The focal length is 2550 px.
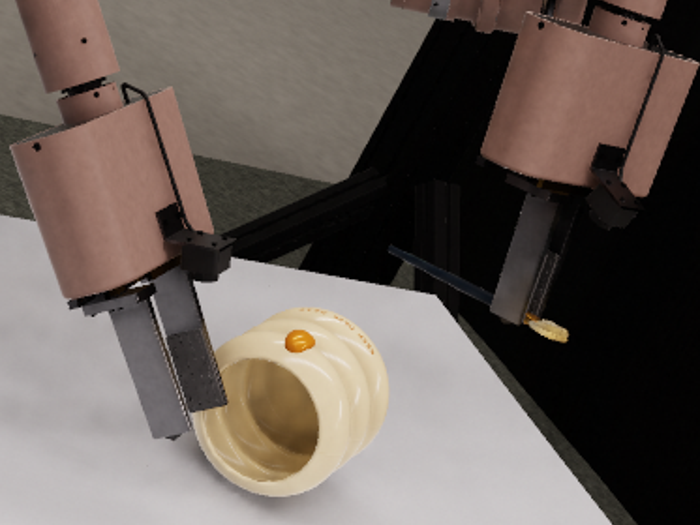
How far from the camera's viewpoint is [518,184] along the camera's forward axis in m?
1.63

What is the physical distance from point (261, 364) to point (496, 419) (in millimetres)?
256

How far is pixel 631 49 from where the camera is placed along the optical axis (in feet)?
5.28

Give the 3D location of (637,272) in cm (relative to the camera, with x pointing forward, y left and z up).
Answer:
(335.4, -37.8, -1.4)

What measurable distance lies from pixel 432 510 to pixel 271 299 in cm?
23.8

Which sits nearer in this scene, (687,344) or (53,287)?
(53,287)

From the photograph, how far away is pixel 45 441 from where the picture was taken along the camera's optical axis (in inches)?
60.36

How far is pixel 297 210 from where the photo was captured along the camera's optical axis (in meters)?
3.06

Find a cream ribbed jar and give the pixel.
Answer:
[284,398]

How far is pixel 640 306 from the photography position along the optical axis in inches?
131.75

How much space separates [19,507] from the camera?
1.46 meters

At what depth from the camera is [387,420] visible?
5.811 ft

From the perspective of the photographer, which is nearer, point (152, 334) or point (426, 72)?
point (152, 334)

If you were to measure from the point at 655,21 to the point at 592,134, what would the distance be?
5.942ft

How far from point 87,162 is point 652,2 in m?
0.39

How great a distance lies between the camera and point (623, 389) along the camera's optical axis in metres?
3.37

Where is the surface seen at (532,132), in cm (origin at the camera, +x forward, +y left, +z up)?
(158.5, -11.3, 8.1)
